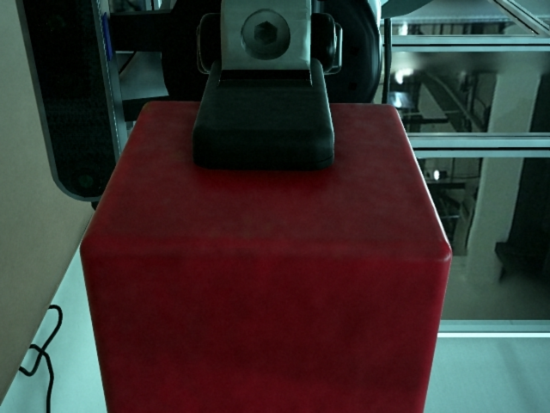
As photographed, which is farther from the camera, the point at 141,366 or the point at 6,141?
the point at 6,141

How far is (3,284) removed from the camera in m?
0.801

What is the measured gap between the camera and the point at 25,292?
34.28 inches

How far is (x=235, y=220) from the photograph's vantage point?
88 millimetres

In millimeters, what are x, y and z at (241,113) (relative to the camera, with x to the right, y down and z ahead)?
(-5, -15, 105)

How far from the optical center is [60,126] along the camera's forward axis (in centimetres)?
25.2

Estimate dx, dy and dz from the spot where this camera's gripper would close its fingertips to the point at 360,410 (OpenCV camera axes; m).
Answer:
(0.016, 0.009, 0.001)

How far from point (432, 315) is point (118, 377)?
1.78 inches

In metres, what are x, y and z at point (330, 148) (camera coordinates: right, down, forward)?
(0.008, -0.009, 0.100)

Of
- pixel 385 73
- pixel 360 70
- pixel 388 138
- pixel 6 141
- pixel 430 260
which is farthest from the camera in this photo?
pixel 6 141

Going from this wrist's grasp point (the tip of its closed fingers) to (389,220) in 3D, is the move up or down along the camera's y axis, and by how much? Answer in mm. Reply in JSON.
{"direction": "up", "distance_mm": 19}

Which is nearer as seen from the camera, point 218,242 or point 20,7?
point 218,242

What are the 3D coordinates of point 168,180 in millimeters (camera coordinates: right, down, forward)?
(-16, -4, 97)

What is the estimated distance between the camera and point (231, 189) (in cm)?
9.5

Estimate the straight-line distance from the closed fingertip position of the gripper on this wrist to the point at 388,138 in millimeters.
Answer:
42

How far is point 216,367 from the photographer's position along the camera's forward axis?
3.67 inches

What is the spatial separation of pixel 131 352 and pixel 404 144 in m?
0.054

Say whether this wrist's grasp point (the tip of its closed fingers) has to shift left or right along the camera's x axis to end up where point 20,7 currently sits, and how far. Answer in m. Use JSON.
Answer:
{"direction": "left", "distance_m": 0.086}

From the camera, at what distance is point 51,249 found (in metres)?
0.972

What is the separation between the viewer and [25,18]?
23.1 cm

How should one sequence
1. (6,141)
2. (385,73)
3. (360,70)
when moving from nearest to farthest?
(360,70) → (385,73) → (6,141)

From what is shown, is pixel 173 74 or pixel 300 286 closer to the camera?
pixel 300 286

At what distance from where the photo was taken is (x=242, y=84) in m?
0.115

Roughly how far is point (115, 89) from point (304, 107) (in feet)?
0.545

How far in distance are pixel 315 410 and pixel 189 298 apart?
0.027 m

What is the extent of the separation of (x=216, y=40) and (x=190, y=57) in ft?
0.299

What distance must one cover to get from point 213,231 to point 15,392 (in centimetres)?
86.9
